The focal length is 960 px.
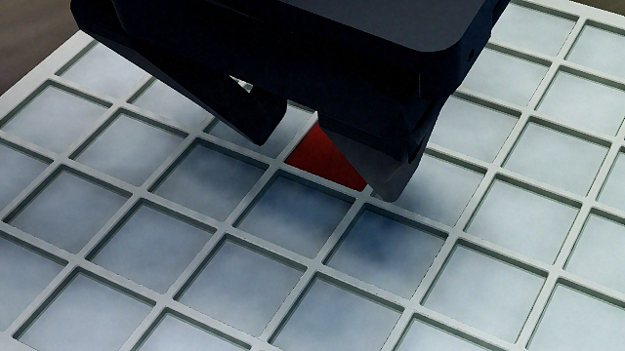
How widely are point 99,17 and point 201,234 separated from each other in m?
0.081

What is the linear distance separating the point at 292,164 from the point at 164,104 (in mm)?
52

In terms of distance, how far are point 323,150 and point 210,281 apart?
5.7cm

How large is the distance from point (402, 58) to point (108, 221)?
135 millimetres

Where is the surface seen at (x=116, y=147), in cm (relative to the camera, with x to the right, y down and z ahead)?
(-6.1, -0.9, 29.9)

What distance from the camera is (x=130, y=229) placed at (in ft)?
0.901

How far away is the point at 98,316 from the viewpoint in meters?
0.253

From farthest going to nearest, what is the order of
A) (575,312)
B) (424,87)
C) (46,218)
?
(46,218) → (575,312) → (424,87)

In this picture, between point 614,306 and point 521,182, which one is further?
point 521,182

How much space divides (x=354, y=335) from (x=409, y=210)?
0.048 metres

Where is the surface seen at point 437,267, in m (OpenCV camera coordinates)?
(0.034, 0.025, 0.261)

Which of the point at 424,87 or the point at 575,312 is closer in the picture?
the point at 424,87

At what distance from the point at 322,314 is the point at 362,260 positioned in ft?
0.071

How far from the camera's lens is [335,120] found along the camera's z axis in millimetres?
188

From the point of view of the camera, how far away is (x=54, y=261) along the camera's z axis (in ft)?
0.874

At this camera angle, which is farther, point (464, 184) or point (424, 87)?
point (464, 184)

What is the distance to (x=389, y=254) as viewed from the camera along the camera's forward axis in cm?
26.8

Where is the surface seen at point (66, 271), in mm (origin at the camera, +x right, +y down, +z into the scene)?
(-66, 26, 260)

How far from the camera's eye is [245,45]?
0.190 metres

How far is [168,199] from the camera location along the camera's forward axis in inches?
11.15

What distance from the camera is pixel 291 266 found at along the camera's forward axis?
10.44 inches

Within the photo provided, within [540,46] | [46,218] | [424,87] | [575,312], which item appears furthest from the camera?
[540,46]

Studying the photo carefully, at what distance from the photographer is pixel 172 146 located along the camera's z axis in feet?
0.981
